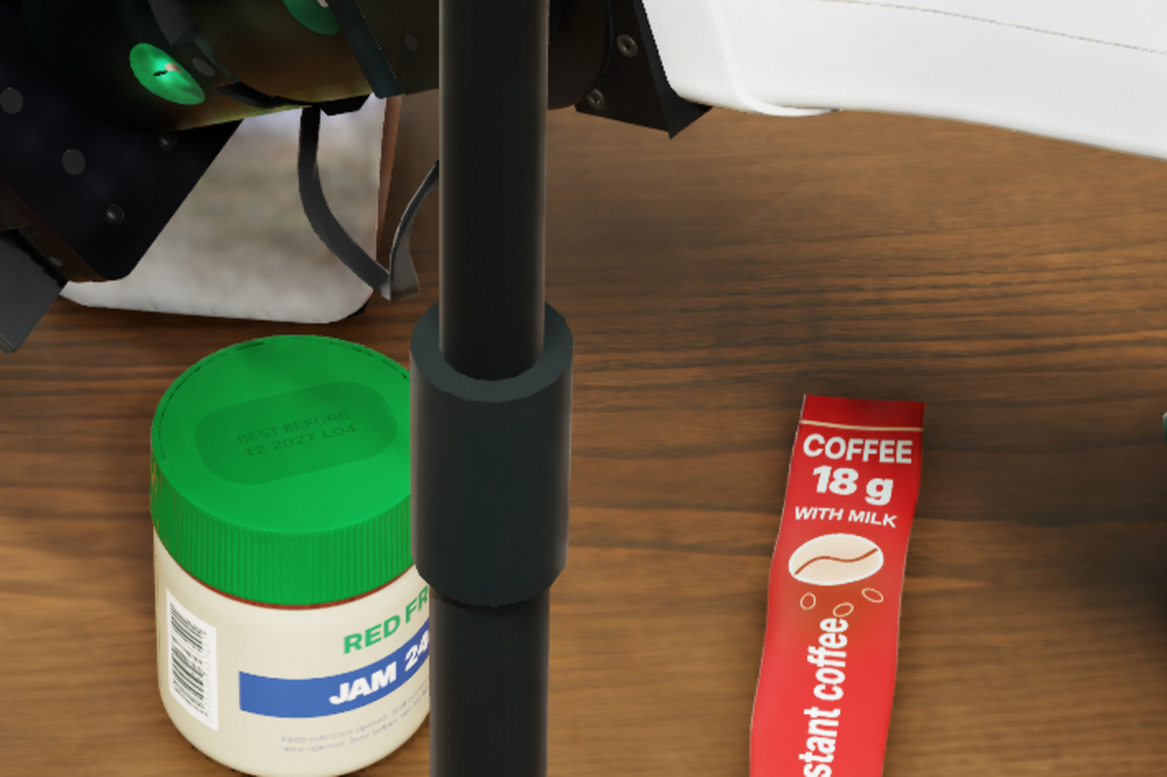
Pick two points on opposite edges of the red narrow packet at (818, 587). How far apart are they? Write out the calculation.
Actual span ≈ 3.3 cm
Edge pixels: (769, 581), (900, 597)
Span in pixels = √((900 − 769)² + (597 − 581)²) = 132 px
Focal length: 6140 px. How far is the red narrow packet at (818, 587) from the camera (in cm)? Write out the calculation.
Depth = focal length × actual span / span in pixels = 6140 × 3.3 / 132 = 153.5 cm
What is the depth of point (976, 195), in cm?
160.5
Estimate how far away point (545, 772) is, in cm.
88.0
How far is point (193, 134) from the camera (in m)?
1.215
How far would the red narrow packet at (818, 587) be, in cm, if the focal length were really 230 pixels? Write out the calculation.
Depth = focal length × actual span / span in pixels = 230 × 3.3 / 132 = 5.8 cm
